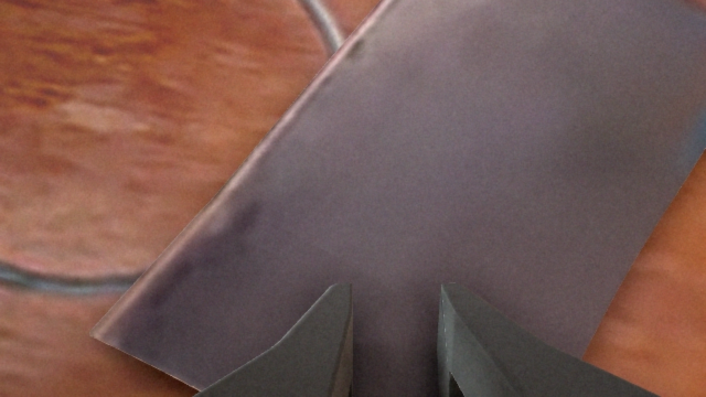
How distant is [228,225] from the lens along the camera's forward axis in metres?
0.141

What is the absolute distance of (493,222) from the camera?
13.7cm

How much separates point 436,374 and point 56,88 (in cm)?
9.1

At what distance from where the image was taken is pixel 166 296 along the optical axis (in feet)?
0.437

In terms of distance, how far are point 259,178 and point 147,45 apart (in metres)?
0.041

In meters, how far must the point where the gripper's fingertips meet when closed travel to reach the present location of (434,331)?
0.007

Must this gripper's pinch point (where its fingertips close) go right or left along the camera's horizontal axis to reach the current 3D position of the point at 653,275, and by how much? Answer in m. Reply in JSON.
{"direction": "right", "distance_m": 0.044}

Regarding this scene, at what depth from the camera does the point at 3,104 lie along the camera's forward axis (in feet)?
0.509

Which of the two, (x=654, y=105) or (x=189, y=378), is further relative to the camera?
(x=654, y=105)

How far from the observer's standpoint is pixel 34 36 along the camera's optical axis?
0.164 meters

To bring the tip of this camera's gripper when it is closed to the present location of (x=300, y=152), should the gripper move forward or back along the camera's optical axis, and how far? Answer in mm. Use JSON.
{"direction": "forward", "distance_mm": 23}

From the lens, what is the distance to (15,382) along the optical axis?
0.128 metres

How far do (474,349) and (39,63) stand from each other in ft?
0.362

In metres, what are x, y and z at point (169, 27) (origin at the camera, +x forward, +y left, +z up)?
(0.167, 0.037, 0.035)

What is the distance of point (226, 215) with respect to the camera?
0.142 m

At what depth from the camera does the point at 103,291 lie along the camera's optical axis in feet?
0.450

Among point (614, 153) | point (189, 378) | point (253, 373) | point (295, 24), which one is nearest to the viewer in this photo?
point (253, 373)

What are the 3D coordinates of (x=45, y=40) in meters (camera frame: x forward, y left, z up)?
(0.163, 0.061, 0.031)

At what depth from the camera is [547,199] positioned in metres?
0.140

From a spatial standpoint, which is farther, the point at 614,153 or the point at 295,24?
the point at 295,24

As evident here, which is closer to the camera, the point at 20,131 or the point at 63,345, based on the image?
the point at 63,345

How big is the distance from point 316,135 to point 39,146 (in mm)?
51

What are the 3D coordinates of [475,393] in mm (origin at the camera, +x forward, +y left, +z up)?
(92, -14, -22)

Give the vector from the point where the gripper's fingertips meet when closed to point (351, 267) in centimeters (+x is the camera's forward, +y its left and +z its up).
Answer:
(0.9, 0.7, 0.7)

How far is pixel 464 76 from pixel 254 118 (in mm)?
40

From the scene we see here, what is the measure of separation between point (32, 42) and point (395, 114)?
2.92 inches

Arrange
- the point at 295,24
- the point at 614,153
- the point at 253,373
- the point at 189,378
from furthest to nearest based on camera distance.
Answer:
the point at 295,24
the point at 614,153
the point at 189,378
the point at 253,373
